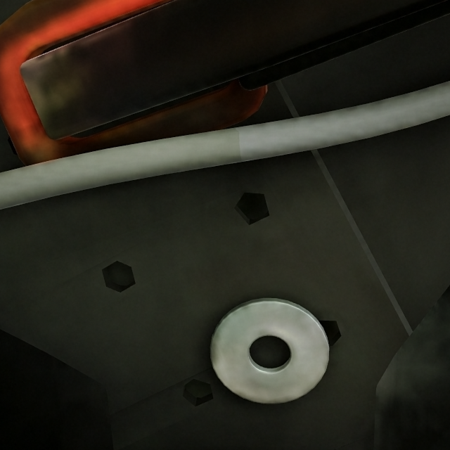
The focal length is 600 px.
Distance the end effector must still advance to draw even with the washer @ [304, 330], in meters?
About 0.024 m
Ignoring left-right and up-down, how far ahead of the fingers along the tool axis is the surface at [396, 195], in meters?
About 0.039 m
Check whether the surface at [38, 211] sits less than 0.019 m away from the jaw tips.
No
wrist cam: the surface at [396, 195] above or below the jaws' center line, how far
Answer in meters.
0.020 m up
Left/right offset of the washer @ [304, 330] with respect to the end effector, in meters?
0.008 m right
